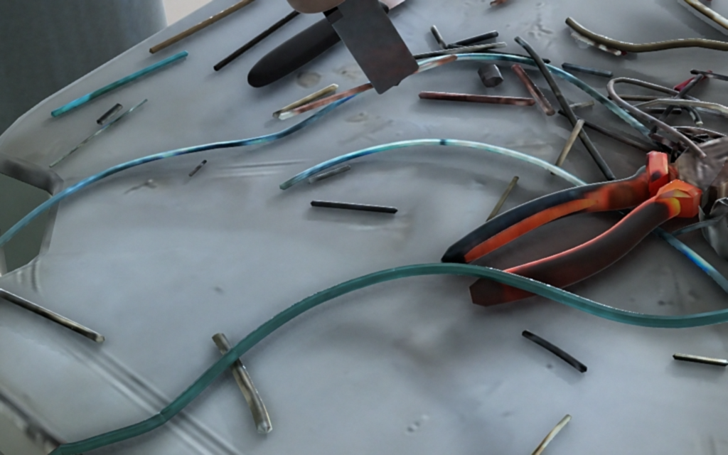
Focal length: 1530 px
The teal cable located at <634, 319> appears at a camera distance of 69.4 cm.
The long dark rod located at <566, 108> sits 85.5 cm from the camera.
From the viewpoint of this photo, the spot at pixel <568, 279> is 74.8 cm away.
The photo places the curved blue strip located at <369, 150> at a depth of 84.7 cm.
Between the spot at pixel <318, 308> and the spot at pixel <330, 82>, the object deeper in the scene is the spot at pixel <330, 82>.
Of the spot at pixel <249, 406> and the spot at pixel <102, 23>, the more distant from the viewpoint is the spot at pixel <102, 23>.
As the crow flies, the long dark rod located at <566, 108> to the teal cable located at <634, 319> is 19.4 cm.
Looking through the camera, the spot at pixel <484, 104> is about 87.8 cm away.
